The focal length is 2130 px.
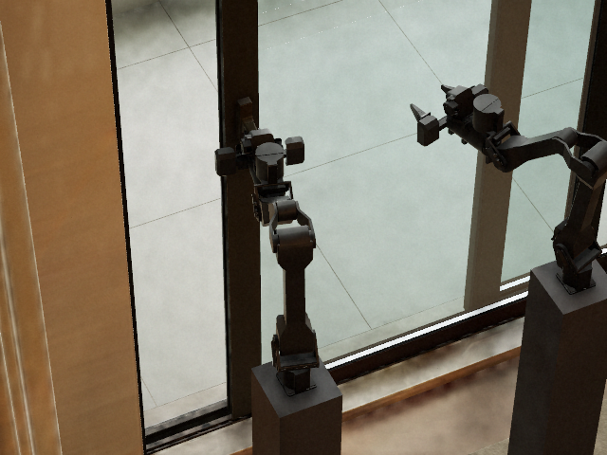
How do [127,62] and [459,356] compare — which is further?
[127,62]

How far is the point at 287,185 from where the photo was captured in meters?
4.31

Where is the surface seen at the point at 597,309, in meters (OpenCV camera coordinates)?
(0.617, 0.173, 4.480)

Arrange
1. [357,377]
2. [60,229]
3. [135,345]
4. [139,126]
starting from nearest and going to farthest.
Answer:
[60,229] < [135,345] < [357,377] < [139,126]

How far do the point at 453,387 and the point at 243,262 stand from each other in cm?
81.2

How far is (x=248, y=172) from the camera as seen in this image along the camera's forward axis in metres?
4.65

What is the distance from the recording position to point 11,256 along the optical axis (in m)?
4.11

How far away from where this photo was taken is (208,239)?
18.770 ft

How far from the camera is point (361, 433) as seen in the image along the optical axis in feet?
17.34

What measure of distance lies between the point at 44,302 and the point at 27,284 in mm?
329

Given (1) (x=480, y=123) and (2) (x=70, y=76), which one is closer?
(2) (x=70, y=76)

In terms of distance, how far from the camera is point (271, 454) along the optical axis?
439.7 centimetres

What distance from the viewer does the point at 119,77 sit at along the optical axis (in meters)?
6.15

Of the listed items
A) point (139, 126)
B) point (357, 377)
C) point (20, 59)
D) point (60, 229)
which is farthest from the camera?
point (139, 126)

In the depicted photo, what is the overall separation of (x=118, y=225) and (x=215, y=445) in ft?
3.12

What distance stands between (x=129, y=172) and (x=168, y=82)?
0.37 m

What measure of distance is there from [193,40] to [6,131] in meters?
2.42

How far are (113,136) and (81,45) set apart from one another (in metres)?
0.27

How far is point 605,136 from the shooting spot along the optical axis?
202.01 inches

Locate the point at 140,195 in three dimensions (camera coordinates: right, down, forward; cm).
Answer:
(-44.5, -8.7, 583.0)

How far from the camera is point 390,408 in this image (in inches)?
210.23

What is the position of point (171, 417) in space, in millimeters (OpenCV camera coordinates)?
(-330, 474, 5308)
